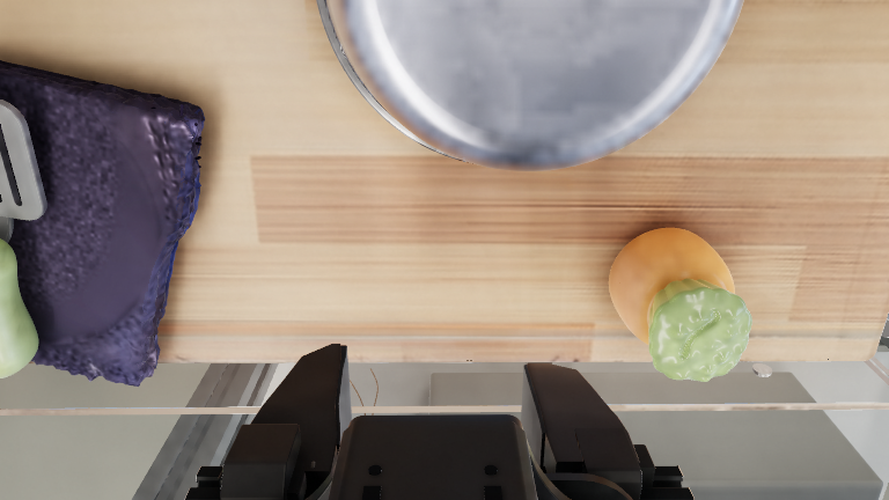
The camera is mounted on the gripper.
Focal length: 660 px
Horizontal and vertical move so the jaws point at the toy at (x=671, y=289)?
69 mm right / 16 mm up
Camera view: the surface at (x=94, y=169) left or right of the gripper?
Left
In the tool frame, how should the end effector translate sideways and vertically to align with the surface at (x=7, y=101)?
125 mm left / 68 mm up
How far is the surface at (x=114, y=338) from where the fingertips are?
117 mm
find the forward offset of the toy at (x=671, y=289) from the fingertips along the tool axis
26 mm
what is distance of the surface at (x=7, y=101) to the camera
192 mm
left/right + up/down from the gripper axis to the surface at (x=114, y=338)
108 mm left / 10 mm down
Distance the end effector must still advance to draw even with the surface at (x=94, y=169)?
43 mm
